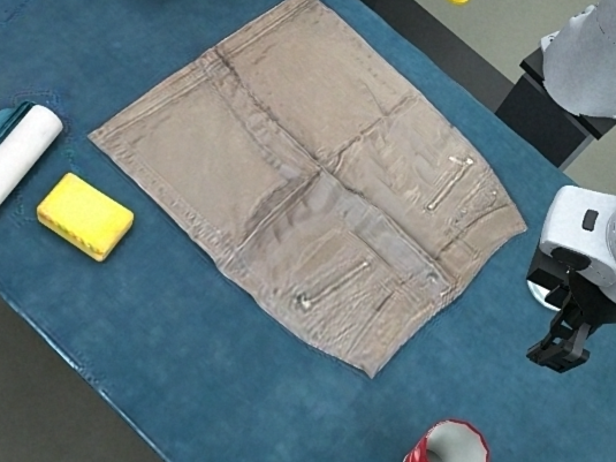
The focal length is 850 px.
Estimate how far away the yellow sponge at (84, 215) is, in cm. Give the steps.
Physical size ≈ 10.4 cm
Edge pixels: (50, 192), (119, 239)
Apparent size = √((119 - 50)² + (239 - 192)²) = 83 px
Depth = focal length × physical size / apparent size = 850 × 10.4 / 83 = 106.5 cm
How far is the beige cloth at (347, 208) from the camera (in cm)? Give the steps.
Physical size ≈ 49.3 cm
Edge pixels: (198, 58), (445, 307)
Apparent size = √((445 - 198)² + (307 - 58)²) = 351 px
Depth = focal length × physical size / apparent size = 850 × 49.3 / 351 = 119.4 cm
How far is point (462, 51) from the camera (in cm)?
207.2
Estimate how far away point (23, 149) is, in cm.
105.5
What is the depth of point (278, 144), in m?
1.174
